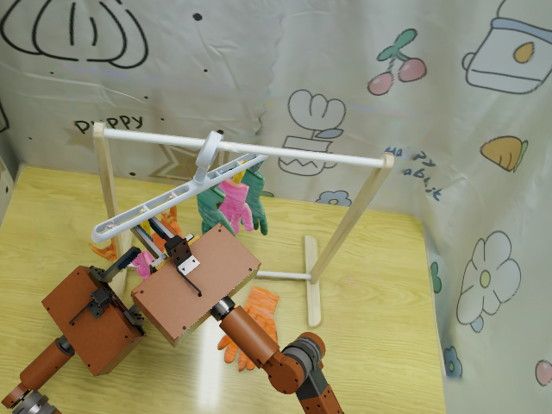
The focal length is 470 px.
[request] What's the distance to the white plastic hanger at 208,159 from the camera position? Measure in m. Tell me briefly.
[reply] Somewhere near 0.673 meters.
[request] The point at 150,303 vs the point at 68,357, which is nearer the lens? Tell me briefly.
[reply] Looks like the point at 150,303.
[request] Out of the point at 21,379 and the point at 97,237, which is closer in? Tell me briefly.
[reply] The point at 97,237, by the look of it.
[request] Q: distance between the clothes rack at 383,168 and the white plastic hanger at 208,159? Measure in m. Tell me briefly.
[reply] About 0.266 meters apart.
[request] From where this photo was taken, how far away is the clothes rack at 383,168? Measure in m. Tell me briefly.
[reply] Approximately 0.724 meters.
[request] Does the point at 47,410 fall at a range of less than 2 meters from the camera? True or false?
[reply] true
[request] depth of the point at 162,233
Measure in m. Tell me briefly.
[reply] Its depth is about 0.676 meters.
